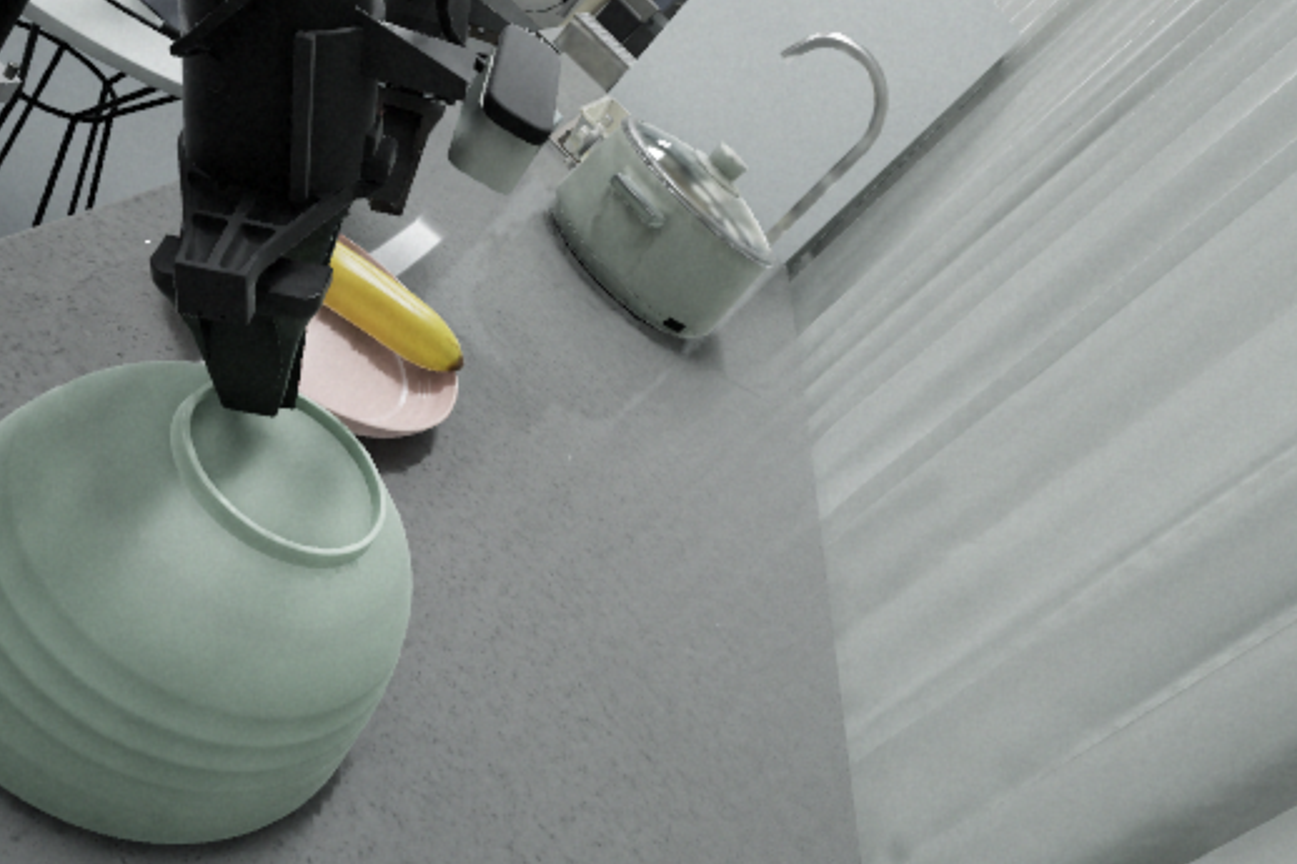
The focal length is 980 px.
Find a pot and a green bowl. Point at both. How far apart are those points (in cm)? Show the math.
Pot: at (664, 244), depth ≈ 101.8 cm
Green bowl: at (146, 602), depth ≈ 30.2 cm
Difference in the image plane ≈ 30.1 cm
Depth difference = 101.8 − 30.2 = 71.6 cm
Distance = √(difference in the image plane² + depth difference²) = √(30.1² + 71.6²) = 77.7 cm
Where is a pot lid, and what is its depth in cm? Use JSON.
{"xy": [684, 164], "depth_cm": 104.5}
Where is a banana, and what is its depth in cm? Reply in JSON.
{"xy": [399, 326], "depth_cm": 61.7}
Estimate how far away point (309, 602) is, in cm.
33.2
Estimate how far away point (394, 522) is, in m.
0.394
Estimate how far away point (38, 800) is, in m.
0.307
